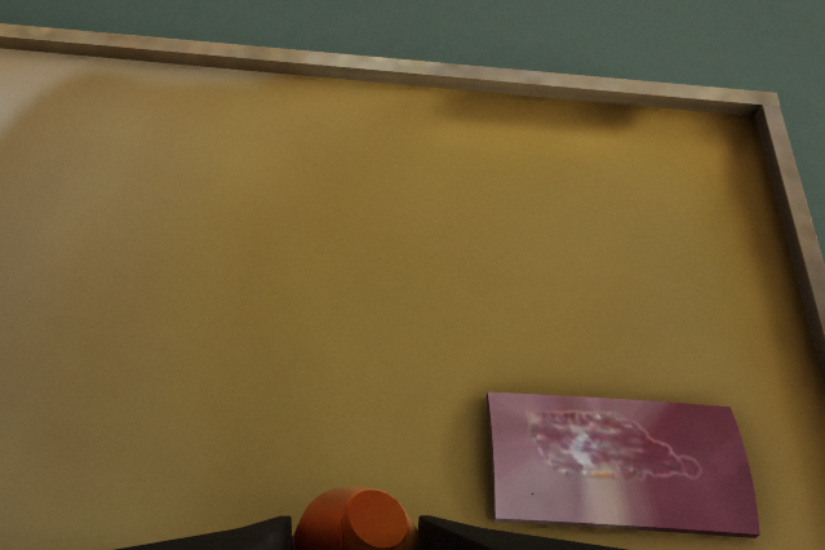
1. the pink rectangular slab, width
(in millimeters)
33
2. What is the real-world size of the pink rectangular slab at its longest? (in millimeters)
64
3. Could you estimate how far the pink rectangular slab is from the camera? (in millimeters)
220
